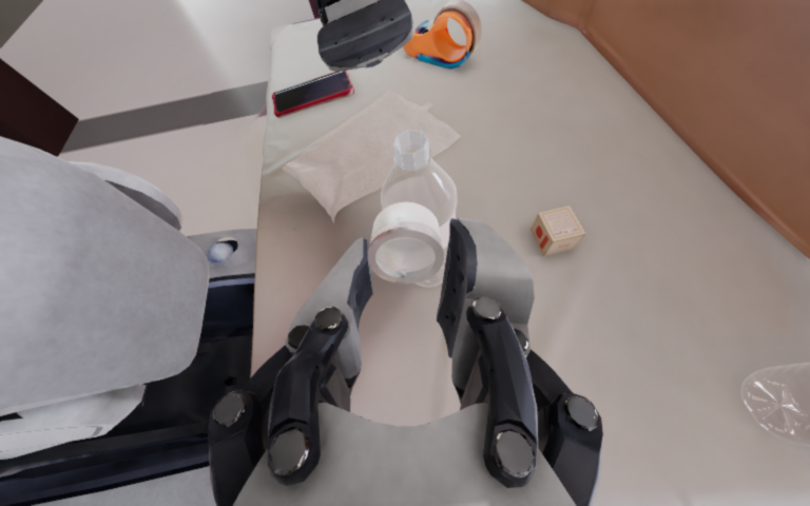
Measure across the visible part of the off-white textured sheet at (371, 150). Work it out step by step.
Physical size ≈ 26.2 cm
Endpoints: (312, 193), (428, 111)
Size in pixels = √((428 − 312)² + (193 − 111)²) = 142 px
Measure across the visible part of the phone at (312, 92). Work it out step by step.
Physical size ≈ 16.7 cm
Endpoints: (273, 105), (351, 81)
Size in pixels = √((351 − 273)² + (105 − 81)²) = 82 px
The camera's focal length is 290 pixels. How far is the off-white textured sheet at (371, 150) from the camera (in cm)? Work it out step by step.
Distance from the camera = focal length × physical size ÷ size in pixels = 290 × 26.2 ÷ 142 = 53.5 cm
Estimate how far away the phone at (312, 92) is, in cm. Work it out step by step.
Distance from the camera = focal length × physical size ÷ size in pixels = 290 × 16.7 ÷ 82 = 59.1 cm
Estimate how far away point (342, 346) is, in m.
0.088
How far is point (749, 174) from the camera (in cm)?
38.6
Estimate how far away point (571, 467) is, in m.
0.065
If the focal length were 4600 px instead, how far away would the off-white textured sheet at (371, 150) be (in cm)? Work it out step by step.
Distance from the camera = focal length × physical size ÷ size in pixels = 4600 × 26.2 ÷ 142 = 848.7 cm
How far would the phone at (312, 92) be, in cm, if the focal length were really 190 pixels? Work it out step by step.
Distance from the camera = focal length × physical size ÷ size in pixels = 190 × 16.7 ÷ 82 = 38.7 cm
